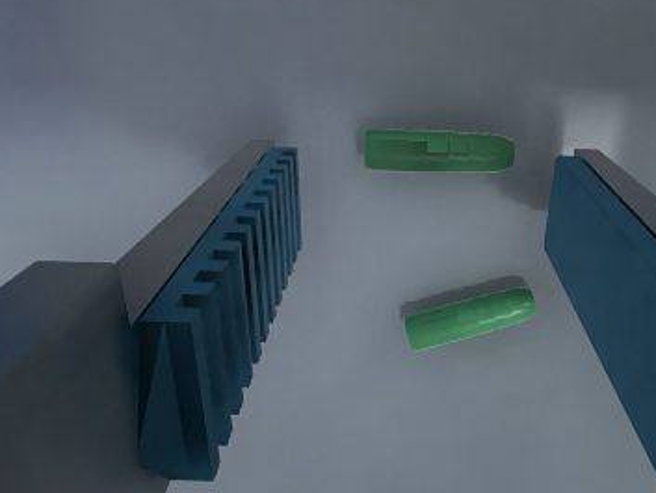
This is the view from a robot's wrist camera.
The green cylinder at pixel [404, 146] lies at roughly 4 inches from the camera.
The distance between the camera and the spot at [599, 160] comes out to 3 inches.
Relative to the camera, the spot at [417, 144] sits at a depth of 3 inches.
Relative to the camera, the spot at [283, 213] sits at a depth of 3 inches.
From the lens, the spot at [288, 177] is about 3 inches away.
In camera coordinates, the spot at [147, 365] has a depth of 2 inches.
